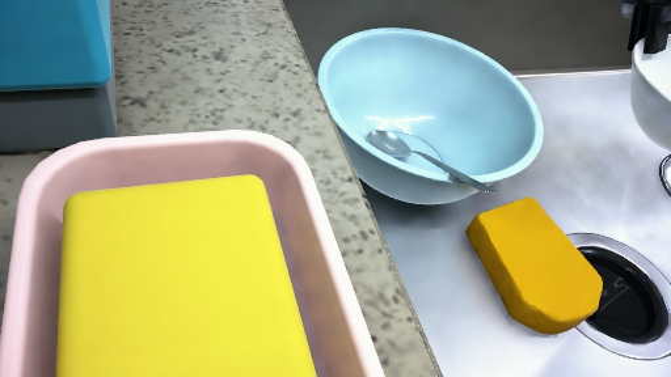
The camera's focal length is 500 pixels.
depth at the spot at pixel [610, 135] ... 54.6 cm
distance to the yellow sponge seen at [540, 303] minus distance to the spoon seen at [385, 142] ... -11.2 cm
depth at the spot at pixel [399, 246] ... 39.7 cm
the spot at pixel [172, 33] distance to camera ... 27.4 cm
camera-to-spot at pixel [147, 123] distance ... 22.5 cm
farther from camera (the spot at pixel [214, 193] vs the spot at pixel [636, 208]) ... The spot at pixel [636, 208]
